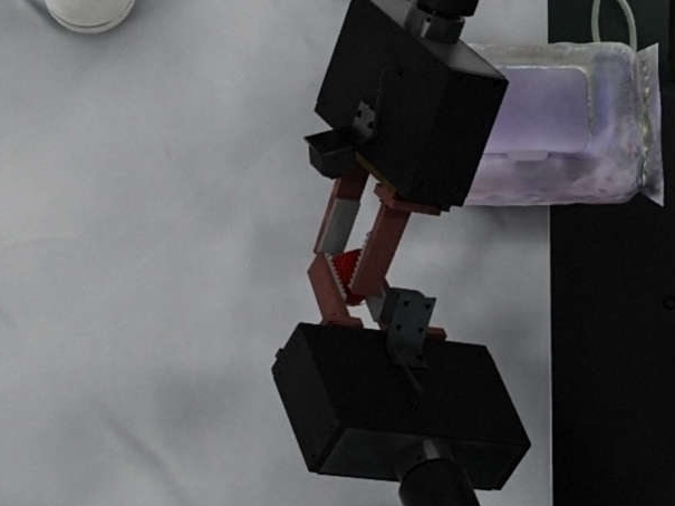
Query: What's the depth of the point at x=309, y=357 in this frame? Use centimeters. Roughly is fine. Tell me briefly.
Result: It's about 177 centimeters away.
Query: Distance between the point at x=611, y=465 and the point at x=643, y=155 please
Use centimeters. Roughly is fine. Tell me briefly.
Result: ~49 centimeters
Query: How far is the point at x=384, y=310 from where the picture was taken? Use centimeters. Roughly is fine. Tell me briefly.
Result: Depth: 181 centimeters.
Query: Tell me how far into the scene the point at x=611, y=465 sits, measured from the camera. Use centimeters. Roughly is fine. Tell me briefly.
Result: Looks like 244 centimeters.
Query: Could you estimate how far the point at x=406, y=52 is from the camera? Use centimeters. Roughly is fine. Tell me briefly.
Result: The camera is 181 centimeters from the point at x=406, y=52.
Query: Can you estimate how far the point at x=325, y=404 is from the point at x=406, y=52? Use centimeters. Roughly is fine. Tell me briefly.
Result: roughly 23 centimeters
